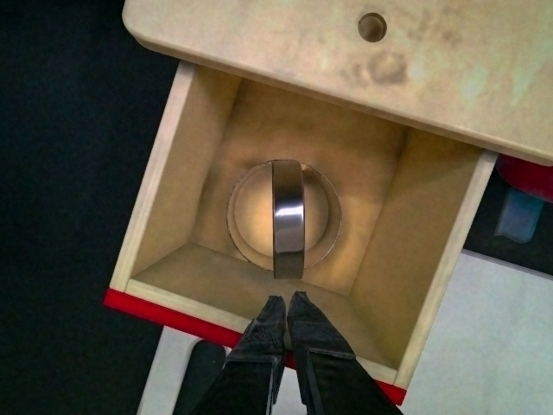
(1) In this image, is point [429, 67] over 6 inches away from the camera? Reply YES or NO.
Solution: NO
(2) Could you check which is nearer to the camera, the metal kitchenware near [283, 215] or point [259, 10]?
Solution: Point [259, 10]
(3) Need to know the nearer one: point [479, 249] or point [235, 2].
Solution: Point [235, 2]
